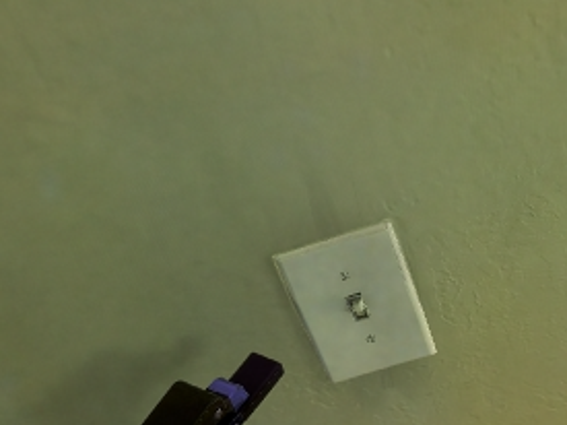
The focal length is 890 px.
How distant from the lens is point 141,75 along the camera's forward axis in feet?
1.672

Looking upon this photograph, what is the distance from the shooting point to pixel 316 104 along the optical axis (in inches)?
20.71

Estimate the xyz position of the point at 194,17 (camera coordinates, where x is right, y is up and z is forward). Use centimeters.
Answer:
(-4.9, 10.7, 49.1)

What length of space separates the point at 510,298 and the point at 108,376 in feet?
0.945

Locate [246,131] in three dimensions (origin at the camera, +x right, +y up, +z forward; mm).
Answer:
(-22, 49, 534)

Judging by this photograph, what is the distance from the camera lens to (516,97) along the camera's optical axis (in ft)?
1.742

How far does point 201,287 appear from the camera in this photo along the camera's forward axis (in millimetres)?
600

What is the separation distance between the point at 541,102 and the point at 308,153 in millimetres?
145

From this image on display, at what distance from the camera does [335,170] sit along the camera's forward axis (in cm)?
55.3

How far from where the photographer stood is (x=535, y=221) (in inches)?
22.99

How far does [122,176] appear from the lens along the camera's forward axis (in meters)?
0.548

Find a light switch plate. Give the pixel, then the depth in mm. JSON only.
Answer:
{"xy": [326, 267], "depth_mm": 591}

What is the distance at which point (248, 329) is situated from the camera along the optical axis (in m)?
0.623
